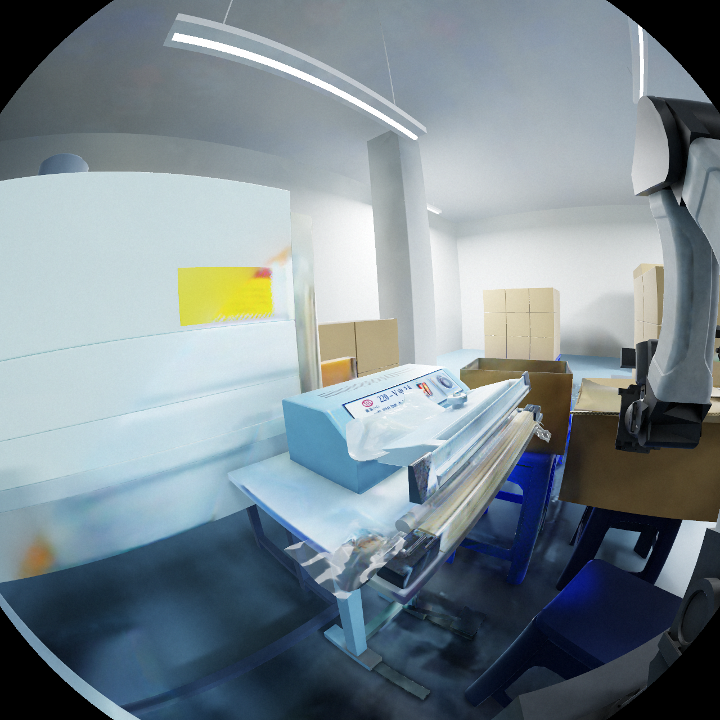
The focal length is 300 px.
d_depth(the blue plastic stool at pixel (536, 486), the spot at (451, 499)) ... 41.1 centimeters
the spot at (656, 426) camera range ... 18.5 centimeters
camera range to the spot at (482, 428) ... 33.8 centimeters
